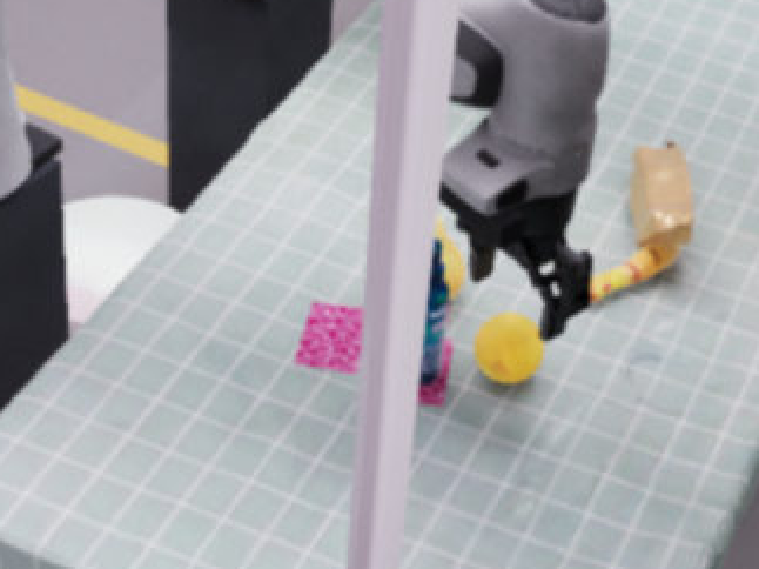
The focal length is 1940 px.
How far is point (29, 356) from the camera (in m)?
2.018
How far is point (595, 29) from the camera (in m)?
1.493
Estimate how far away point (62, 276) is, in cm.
201.6
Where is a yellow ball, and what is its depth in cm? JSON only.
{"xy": [504, 360], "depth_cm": 171.6}
